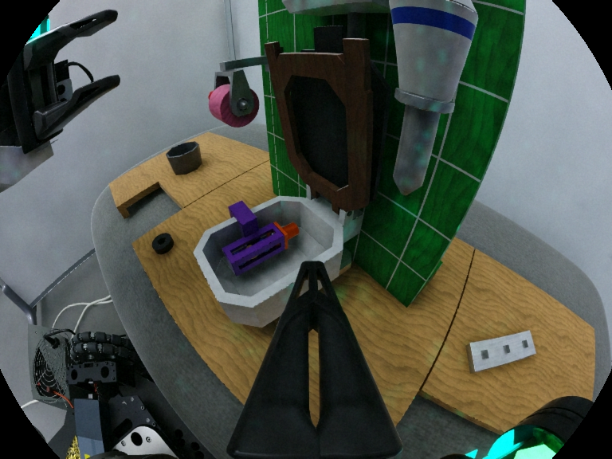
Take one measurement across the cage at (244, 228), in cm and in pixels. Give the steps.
Physical size ≈ 4.7 cm
Edge pixels: (231, 204), (262, 261)
Apparent size = sqrt((262 - 231)^2 + (261 - 204)^2) = 65 px
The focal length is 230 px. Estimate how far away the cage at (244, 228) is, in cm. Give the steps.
Distance = focal length * physical size / apparent size = 230 * 4.7 / 65 = 16.6 cm
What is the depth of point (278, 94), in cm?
12.1
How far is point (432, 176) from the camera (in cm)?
10.4
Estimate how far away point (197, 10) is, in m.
0.461
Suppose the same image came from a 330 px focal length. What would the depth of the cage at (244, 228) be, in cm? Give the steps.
Distance = focal length * physical size / apparent size = 330 * 4.7 / 65 = 23.9 cm
